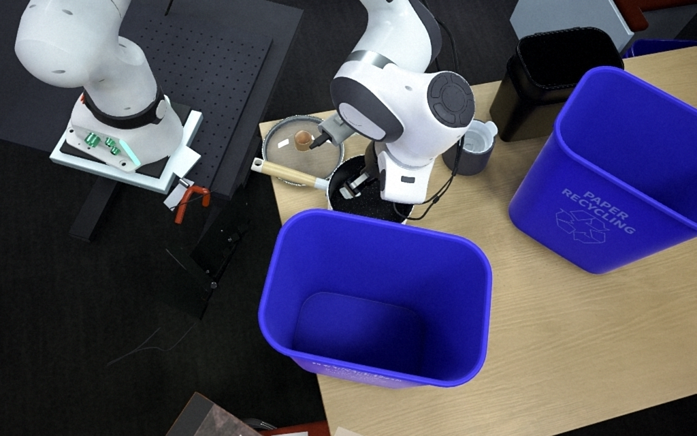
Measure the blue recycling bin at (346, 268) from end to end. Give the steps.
Physical size ≈ 29.1 cm
Edges: (265, 280), (489, 325)
Size in the image = √((489 - 265)² + (325 - 280)²) = 228 px
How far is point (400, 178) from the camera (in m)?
0.751
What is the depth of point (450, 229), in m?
1.051
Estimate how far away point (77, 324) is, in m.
1.641
